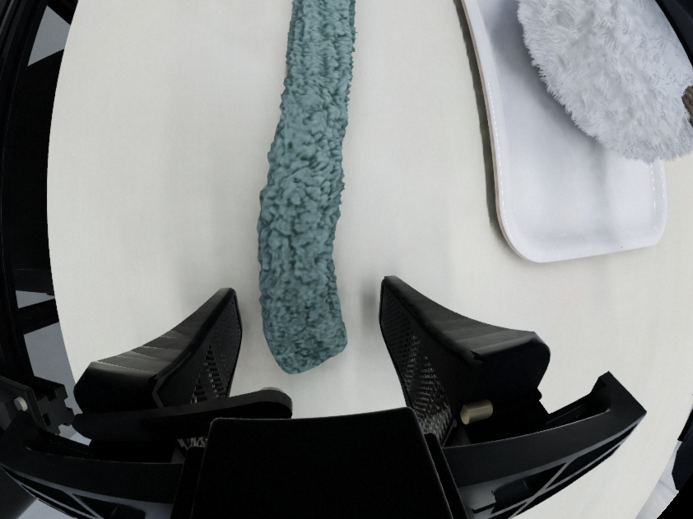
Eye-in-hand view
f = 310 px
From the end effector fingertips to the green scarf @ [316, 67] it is 0.103 m.
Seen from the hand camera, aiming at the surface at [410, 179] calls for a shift up.
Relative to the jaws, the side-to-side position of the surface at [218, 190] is 0.043 m to the left.
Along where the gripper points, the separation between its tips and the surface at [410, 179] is 0.041 m.
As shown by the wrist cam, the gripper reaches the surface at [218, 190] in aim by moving up.
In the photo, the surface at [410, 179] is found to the right of the gripper.
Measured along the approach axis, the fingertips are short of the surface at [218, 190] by 0.043 m.
